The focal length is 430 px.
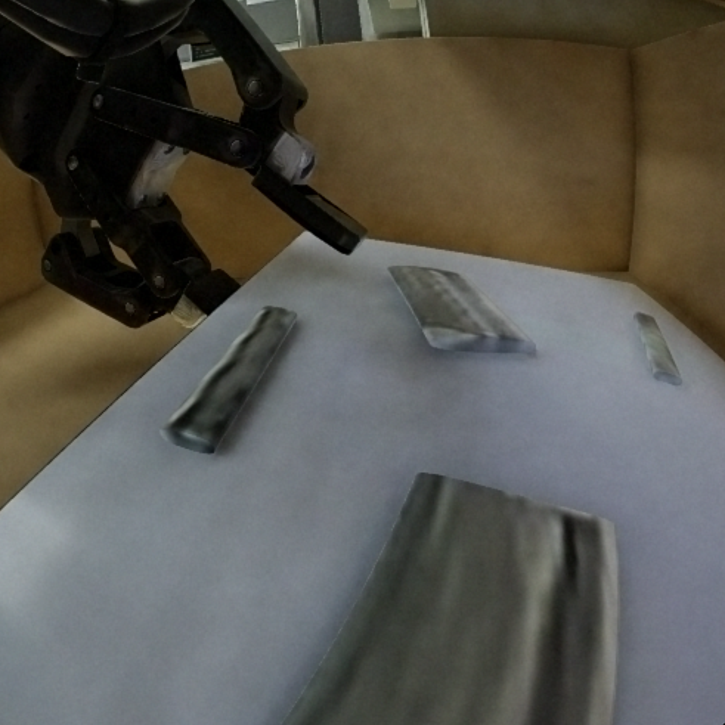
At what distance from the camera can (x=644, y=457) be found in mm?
83

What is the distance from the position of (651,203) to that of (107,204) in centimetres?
28.7

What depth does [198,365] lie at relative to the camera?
95 millimetres

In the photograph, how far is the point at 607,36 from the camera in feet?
0.646

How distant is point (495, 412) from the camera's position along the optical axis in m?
0.095

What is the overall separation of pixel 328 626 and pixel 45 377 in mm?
176

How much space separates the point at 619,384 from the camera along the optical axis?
0.111 metres

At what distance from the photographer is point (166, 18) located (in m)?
0.052

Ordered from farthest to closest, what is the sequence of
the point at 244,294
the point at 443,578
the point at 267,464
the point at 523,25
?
the point at 523,25, the point at 244,294, the point at 267,464, the point at 443,578

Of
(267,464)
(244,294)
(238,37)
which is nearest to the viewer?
(267,464)

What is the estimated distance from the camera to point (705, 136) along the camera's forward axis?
14.4cm

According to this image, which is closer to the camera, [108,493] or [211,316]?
[108,493]

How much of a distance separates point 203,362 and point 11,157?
122 mm

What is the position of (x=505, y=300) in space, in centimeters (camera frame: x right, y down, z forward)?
(5.7, -2.3, 16.1)

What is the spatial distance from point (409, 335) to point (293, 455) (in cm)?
6.0

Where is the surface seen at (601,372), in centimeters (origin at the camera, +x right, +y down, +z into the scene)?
(7.3, 0.6, 11.7)

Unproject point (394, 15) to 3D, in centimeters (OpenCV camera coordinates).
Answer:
(9.2, -64.0, 61.0)

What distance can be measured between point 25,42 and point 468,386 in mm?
182

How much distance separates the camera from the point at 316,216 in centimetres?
11.5

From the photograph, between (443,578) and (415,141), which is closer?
(443,578)

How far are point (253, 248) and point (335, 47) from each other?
14.1cm

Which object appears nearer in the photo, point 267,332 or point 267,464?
point 267,464

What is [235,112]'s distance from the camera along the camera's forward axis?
0.222m
